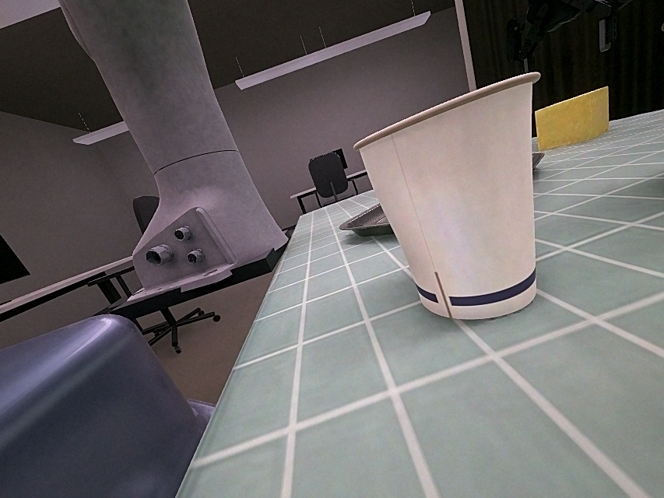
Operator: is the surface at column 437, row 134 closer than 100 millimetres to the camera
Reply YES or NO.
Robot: YES
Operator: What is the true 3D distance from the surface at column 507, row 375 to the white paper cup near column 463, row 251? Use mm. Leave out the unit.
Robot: 43
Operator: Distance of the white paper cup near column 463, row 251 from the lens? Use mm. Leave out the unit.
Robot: 92
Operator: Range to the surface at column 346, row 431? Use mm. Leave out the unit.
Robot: 80
